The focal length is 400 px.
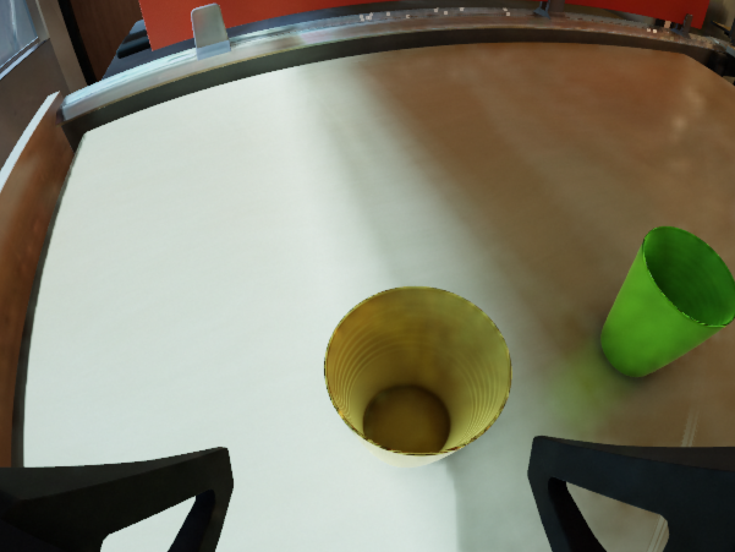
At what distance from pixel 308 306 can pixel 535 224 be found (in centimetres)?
20.5

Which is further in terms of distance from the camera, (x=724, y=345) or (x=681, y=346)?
(x=724, y=345)

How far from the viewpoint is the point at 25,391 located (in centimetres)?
22.9

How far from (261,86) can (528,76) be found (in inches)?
16.09

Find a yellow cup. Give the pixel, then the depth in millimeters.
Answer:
(456, 386), 208 millimeters

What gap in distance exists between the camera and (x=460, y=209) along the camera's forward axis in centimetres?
33.8

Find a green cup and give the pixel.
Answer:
(650, 306)

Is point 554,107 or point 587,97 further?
point 587,97

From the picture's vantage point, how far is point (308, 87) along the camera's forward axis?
50.2 cm

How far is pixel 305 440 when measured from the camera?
0.719ft

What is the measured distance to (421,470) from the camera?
0.206 m

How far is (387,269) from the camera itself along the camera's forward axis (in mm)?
298

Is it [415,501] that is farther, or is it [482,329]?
[415,501]

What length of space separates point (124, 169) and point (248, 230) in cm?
22.3

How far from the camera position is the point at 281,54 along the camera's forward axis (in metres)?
0.549

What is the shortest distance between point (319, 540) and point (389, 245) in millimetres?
217

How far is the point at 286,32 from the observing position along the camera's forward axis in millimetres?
553

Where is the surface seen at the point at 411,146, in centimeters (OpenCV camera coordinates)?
(4.6, -13.6, 40.1)

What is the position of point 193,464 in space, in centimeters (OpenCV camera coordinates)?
(-4.1, 4.4, 8.1)
